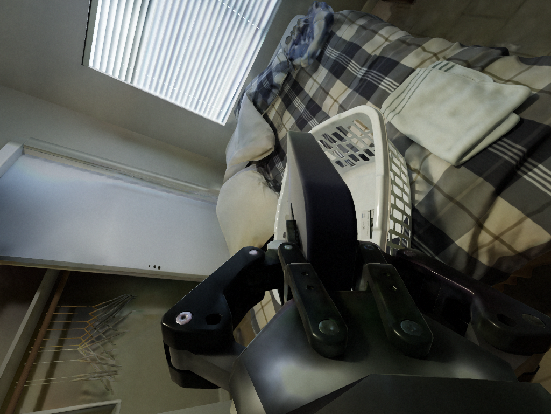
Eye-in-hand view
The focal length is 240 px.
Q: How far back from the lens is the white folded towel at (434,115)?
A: 0.722m
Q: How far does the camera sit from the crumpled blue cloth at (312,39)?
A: 1.381m
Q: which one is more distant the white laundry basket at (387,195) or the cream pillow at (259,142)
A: The cream pillow
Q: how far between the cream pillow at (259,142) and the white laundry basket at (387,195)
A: 1.058m
